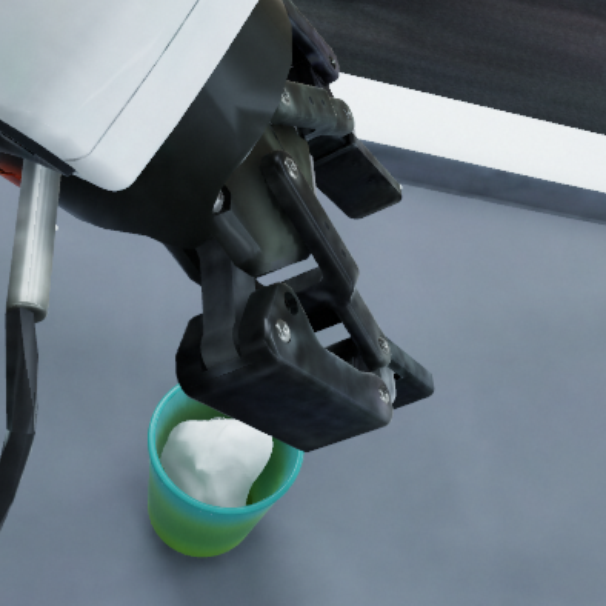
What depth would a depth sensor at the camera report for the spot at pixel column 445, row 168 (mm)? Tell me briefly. It's roughly 607 mm from the lens.
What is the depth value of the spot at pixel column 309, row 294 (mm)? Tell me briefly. Around 252 mm.
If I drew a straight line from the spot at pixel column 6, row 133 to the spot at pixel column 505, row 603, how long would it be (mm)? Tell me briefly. Roughly 401 mm in a straight line.
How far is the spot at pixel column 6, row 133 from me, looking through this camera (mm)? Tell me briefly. It's about 131 mm away.
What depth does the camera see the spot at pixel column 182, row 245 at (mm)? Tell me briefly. Maybe 223 mm.
